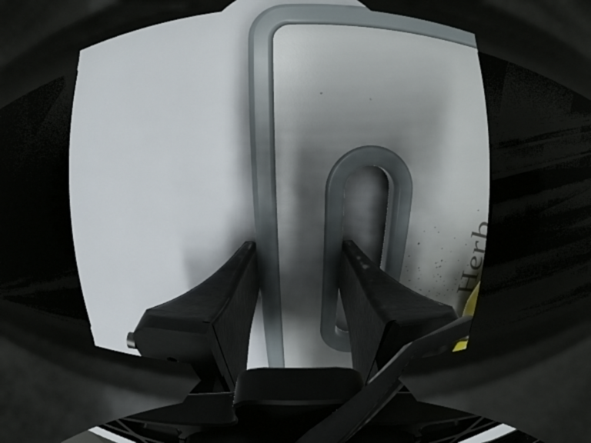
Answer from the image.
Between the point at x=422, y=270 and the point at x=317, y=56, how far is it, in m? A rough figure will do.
0.11 m.
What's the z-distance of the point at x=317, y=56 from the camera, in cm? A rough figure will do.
9 cm.
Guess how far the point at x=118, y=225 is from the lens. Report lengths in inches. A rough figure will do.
5 in.
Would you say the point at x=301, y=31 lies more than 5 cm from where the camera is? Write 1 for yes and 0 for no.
1
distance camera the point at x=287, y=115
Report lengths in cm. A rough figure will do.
10 cm.
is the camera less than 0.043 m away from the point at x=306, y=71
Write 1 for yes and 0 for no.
0
